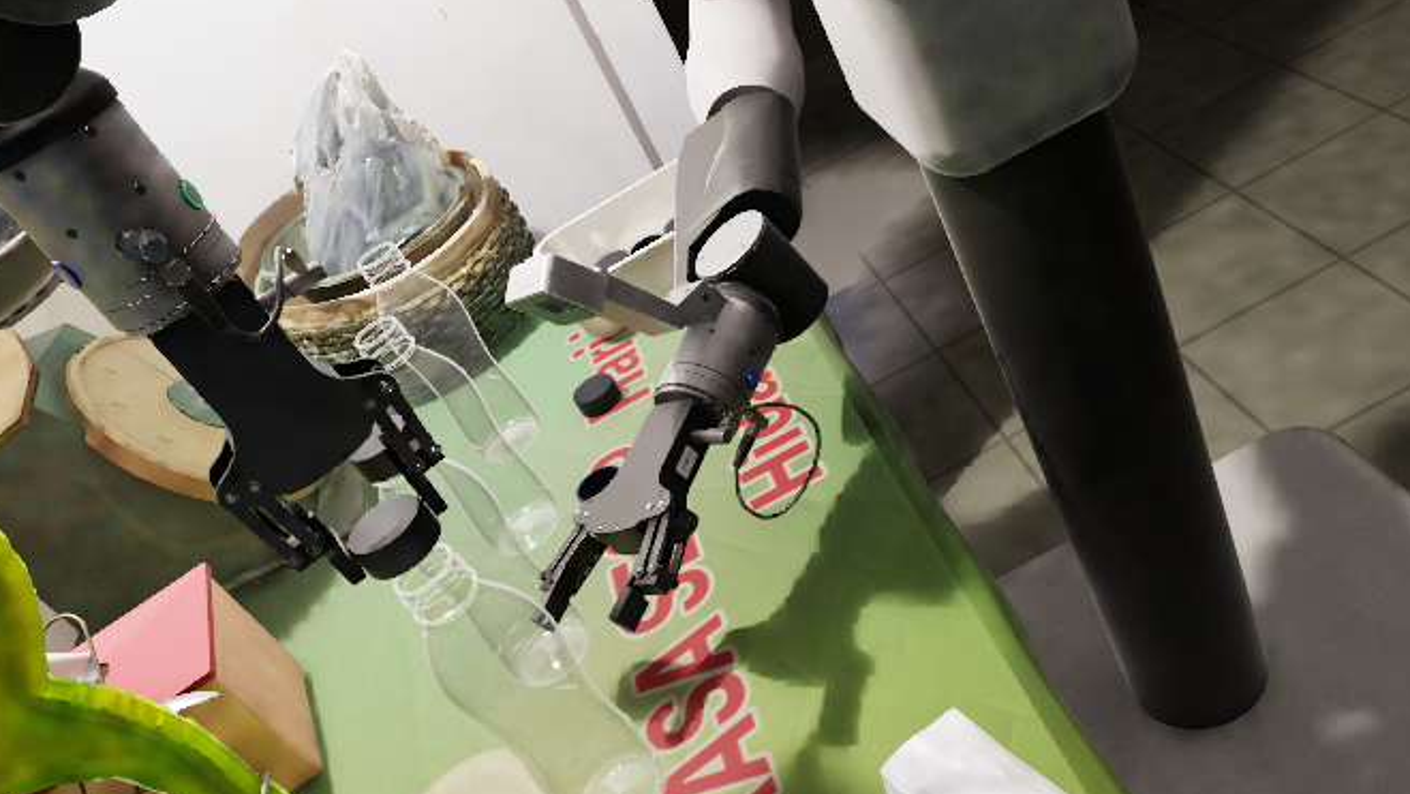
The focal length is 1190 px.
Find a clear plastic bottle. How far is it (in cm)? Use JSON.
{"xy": [473, 662], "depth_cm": 58.6}
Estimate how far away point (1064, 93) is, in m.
0.703
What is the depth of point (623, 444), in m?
0.983
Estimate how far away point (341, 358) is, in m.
1.153
